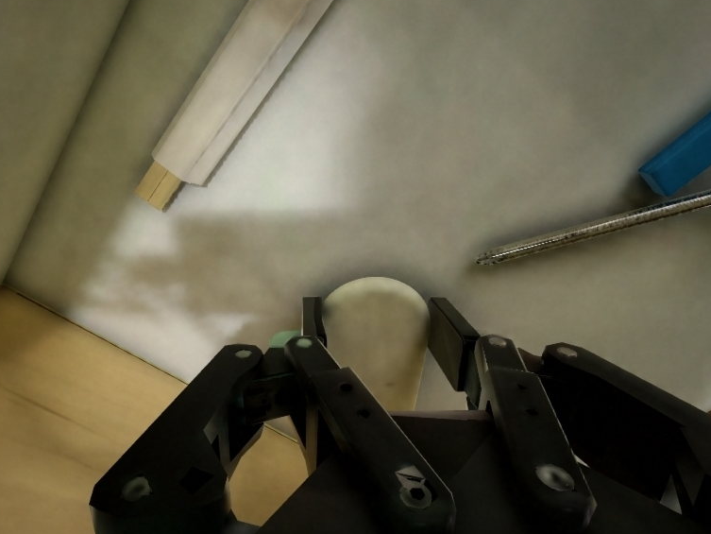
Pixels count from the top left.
The chopsticks @ (185, 157) is at a depth of 5.2 inches.
When the spot at (659, 330) and the spot at (287, 206) are compared by camera distance, the farther is the spot at (659, 330).
The spot at (77, 70) lies at a distance from the chopsticks @ (185, 157) of about 1.6 inches.
